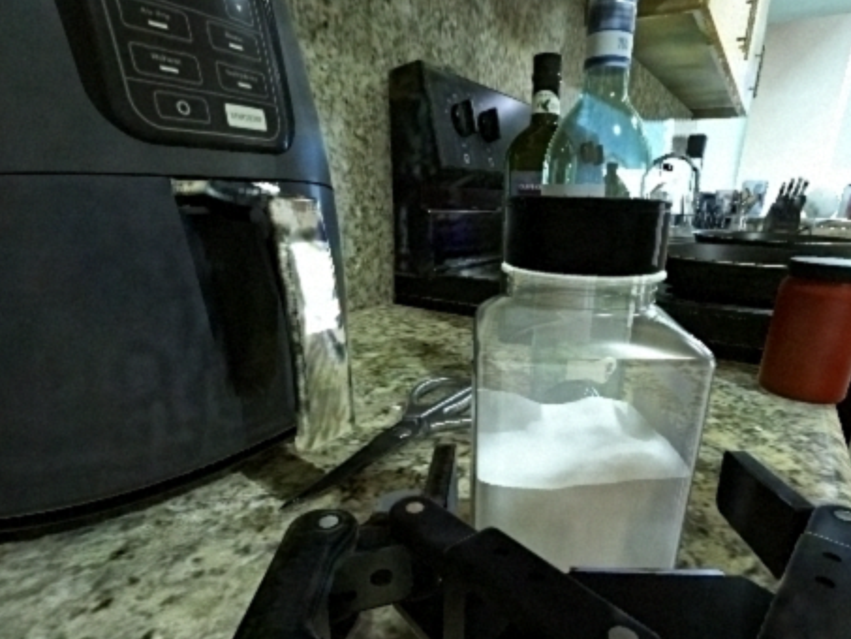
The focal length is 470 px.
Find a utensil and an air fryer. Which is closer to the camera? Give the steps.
Utensil: at (416, 421), depth ≈ 35.4 cm
Air fryer: at (154, 299), depth ≈ 22.2 cm
Comparison: 22.2 < 35.4
Closer to the camera: air fryer
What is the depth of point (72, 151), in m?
0.191
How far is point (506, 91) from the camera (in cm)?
95.7
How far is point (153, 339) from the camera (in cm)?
22.6
